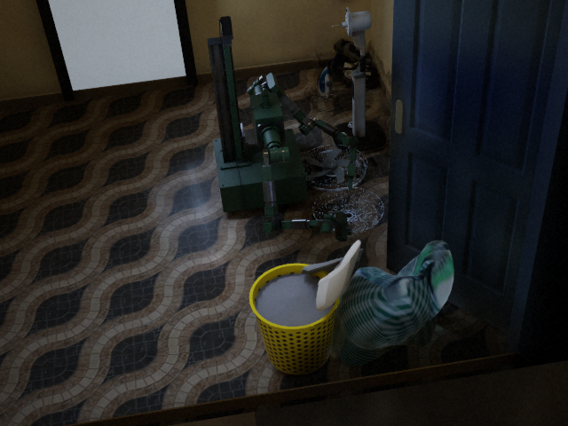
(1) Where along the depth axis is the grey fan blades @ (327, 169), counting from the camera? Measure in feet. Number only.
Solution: 16.5
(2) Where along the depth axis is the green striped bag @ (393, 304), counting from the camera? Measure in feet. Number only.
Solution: 11.4
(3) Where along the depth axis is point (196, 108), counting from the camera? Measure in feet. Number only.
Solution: 18.9
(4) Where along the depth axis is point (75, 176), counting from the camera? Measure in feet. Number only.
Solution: 17.1
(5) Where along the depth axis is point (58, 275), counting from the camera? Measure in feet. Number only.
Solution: 14.8
